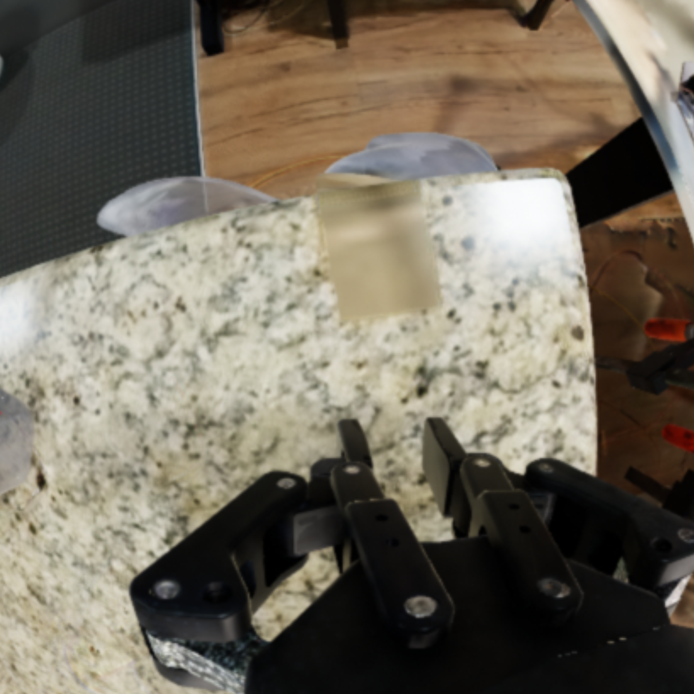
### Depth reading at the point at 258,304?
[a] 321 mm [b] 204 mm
b

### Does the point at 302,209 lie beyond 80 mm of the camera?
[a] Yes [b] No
a

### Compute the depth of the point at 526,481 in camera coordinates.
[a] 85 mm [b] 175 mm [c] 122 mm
c

